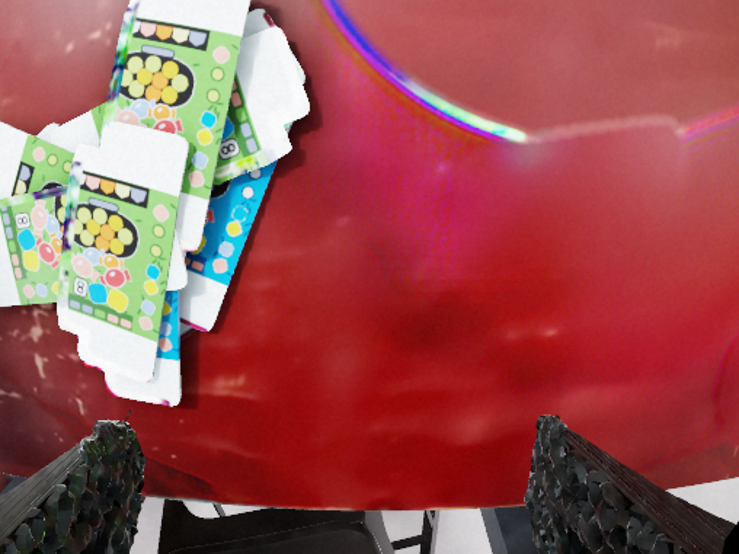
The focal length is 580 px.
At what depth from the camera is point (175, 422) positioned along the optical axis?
1.033ft

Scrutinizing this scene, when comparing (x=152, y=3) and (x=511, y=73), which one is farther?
(x=511, y=73)

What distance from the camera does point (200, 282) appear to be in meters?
0.285

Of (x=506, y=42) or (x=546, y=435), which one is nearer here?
(x=546, y=435)

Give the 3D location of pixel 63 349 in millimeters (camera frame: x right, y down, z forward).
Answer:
(-177, 44, 302)

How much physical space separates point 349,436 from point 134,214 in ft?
0.550

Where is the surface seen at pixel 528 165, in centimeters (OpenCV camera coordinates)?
(8.0, -5.5, 27.9)

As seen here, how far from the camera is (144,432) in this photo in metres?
0.317

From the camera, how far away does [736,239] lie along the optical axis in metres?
0.292

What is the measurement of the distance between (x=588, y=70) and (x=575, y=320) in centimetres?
13.2

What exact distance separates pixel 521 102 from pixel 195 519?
685 mm

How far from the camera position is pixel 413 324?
30.0 centimetres

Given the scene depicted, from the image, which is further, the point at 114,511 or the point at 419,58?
the point at 419,58

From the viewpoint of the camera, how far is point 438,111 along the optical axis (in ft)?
0.888

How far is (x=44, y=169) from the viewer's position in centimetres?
26.2

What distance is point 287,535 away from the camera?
0.649 m

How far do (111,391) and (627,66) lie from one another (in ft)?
1.074
